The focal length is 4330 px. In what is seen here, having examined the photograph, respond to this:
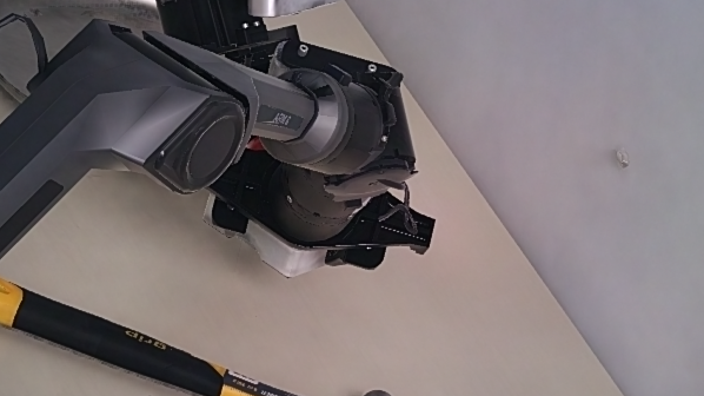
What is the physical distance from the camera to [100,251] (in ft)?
9.46

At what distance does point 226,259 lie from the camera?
293.1 centimetres

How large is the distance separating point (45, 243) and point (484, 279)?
337 millimetres

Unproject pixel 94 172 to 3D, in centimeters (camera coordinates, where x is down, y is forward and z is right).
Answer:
(-1.7, 298.0, -17.7)

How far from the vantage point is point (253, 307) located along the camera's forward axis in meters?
2.88

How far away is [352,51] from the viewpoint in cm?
328.8

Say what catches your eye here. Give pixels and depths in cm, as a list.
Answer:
- hammer [20,308]: 274.1 cm

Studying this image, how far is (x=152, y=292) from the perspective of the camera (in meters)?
2.86

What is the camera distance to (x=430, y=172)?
314.9cm

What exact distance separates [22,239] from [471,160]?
0.43m

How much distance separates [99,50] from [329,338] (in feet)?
1.78

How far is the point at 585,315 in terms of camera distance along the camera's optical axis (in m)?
3.00

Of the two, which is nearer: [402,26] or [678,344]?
[678,344]

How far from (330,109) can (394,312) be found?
1.382 ft

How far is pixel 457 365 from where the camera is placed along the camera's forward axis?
2.90 m

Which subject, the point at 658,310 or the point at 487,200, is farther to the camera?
the point at 487,200

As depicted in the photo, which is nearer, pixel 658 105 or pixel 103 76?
pixel 103 76

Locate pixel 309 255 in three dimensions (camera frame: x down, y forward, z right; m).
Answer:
(0.038, 2.856, -0.028)
